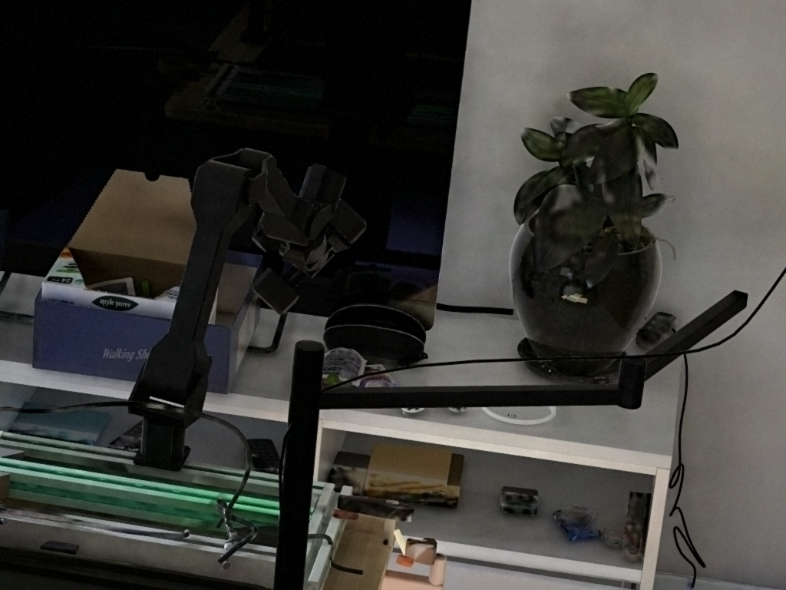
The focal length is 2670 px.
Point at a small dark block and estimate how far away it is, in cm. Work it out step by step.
Position in the image: (515, 505)
Endpoints: (500, 499), (538, 503)
Size in the image = √((538 - 500)² + (503 - 499)²) = 38 px
Real size ≈ 6.0 cm
Depth = focal length × real size / size in the image = 2670 × 6.0 / 38 = 421.6 cm
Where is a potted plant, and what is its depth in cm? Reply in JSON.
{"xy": [595, 230], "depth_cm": 405.9}
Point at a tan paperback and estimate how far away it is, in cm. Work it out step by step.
Position in the image: (392, 474)
Endpoints: (368, 469), (448, 476)
Size in the image = √((448 - 368)² + (476 - 469)²) = 80 px
Real size ≈ 12.9 cm
Depth = focal length × real size / size in the image = 2670 × 12.9 / 80 = 430.5 cm
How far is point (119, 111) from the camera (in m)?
4.246
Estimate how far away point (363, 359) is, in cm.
420.5
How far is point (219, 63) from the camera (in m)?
4.199
